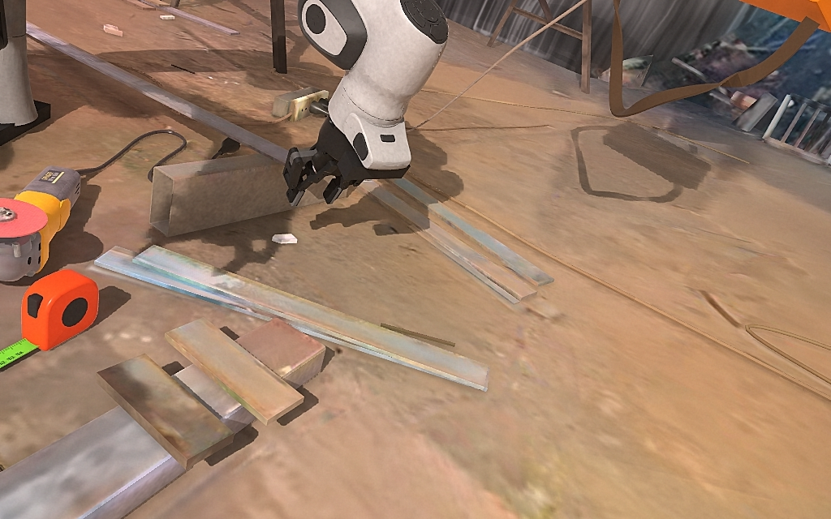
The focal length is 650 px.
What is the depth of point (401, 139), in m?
0.809
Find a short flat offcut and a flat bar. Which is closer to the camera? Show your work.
Short flat offcut: at (253, 383), depth ≈ 64.4 cm
Flat bar: at (218, 284), depth ≈ 84.3 cm
Comparison: 64.4 < 84.3
Answer: short flat offcut
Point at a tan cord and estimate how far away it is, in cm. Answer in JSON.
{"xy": [651, 308], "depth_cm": 114.6}
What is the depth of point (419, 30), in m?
0.700
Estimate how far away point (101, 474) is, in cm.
51.8
